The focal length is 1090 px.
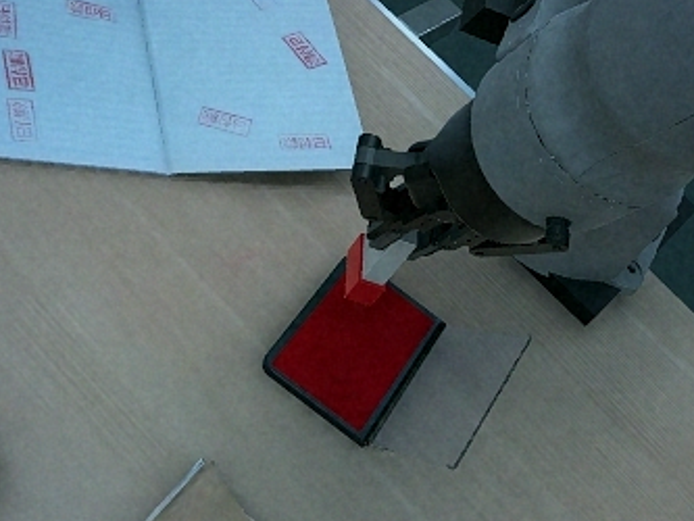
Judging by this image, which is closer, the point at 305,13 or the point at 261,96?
the point at 261,96

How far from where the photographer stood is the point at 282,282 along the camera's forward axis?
0.727 metres

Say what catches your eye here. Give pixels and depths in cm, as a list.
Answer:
- small stamp [367, 261]: 66.1 cm

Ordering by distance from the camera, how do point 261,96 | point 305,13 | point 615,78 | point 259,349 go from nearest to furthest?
1. point 615,78
2. point 259,349
3. point 261,96
4. point 305,13

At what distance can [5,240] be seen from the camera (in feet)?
2.138

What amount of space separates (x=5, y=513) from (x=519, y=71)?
1.115 ft

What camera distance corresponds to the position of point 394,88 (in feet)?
2.953

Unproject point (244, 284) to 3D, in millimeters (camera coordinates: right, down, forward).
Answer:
(-67, 16, 712)

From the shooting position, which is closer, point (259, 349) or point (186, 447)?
point (186, 447)

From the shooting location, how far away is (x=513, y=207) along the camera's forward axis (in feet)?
1.564

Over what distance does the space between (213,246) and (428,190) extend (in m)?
0.214

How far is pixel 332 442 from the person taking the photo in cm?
66.9

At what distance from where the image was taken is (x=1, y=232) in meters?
0.654

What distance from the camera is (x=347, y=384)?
0.689m

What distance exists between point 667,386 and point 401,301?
22.8cm

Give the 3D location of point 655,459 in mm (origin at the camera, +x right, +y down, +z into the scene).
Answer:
(218, 141, 779)

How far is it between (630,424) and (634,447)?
19 millimetres

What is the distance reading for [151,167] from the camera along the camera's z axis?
2.391 feet
